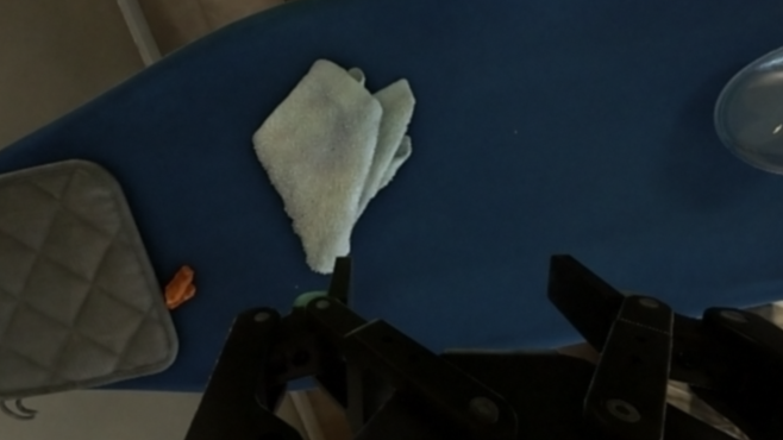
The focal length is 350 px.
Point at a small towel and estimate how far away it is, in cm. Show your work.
Pixel: (314, 131)
Edge pixels: (267, 117), (380, 187)
Apparent span = √((380 − 267)² + (187 − 117)²) = 133 px
Physical span ≈ 10.1 cm
Distance from the camera = focal length × physical span ÷ apparent span = 350 × 10.1 ÷ 133 = 26.6 cm
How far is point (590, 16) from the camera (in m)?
0.261
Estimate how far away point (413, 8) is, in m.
0.266
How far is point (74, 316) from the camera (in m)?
0.322
